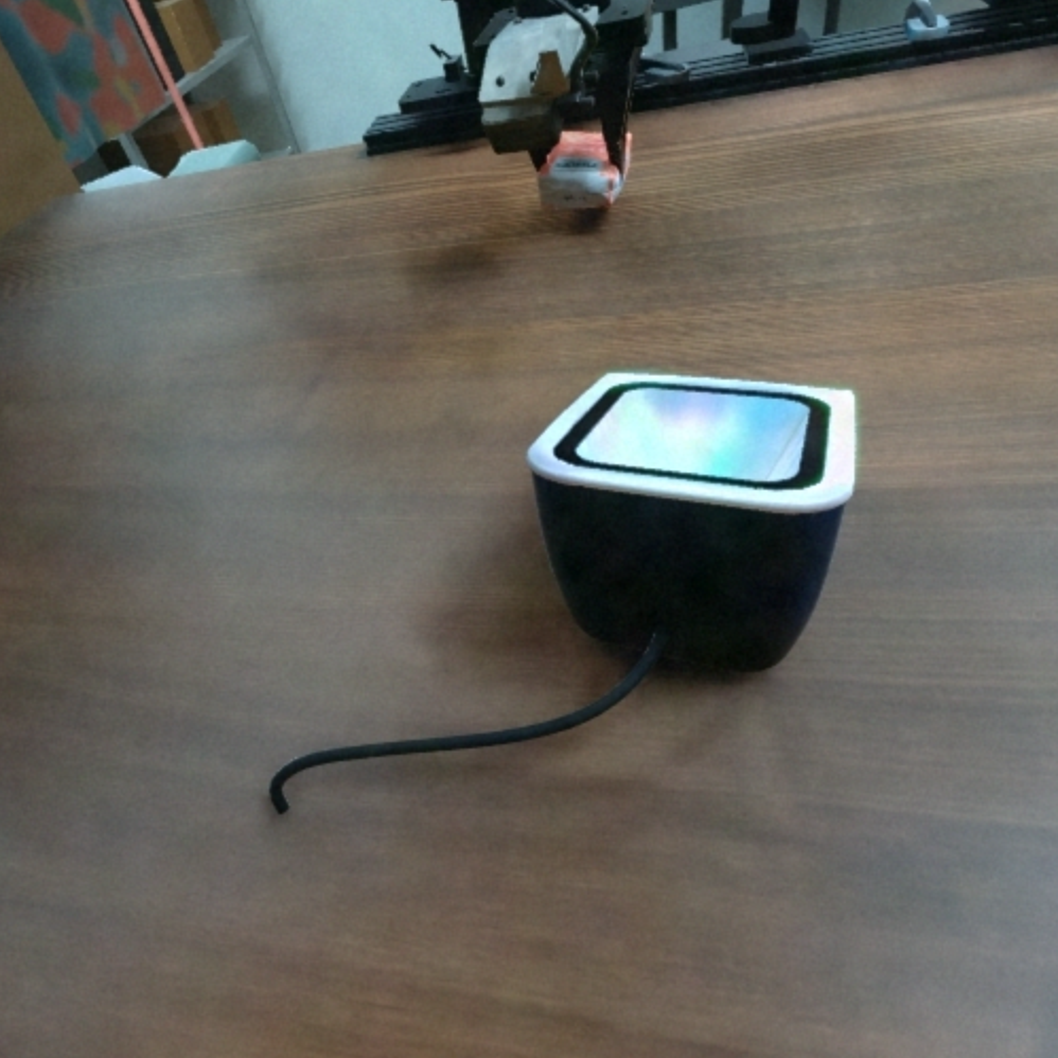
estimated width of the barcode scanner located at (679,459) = 8.1 cm.
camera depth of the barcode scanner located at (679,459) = 24.4 cm.
